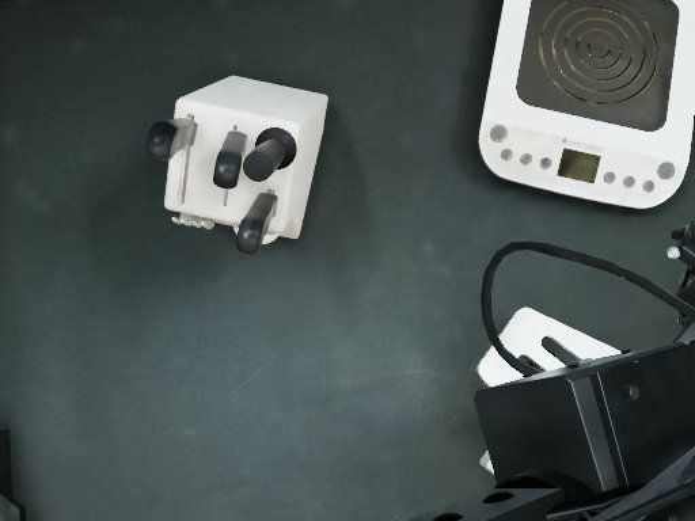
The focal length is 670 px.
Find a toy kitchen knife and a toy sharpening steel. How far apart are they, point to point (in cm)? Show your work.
Toy kitchen knife: pixel (228, 167), depth ≈ 32.4 cm
Toy sharpening steel: pixel (278, 153), depth ≈ 34.1 cm
Offset across the image ≈ 2.4 cm
Depth offset = 34.1 - 32.4 = 1.7 cm
Straight-line distance = √(offset across the image² + depth offset²) = √(2.4² + 1.7²) = 2.9 cm
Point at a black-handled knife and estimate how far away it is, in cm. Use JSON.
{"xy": [182, 134], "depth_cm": 34.1}
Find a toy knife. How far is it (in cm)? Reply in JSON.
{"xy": [250, 232], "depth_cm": 33.5}
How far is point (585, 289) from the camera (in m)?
0.495
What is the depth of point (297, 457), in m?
0.462
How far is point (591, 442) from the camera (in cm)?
14.5
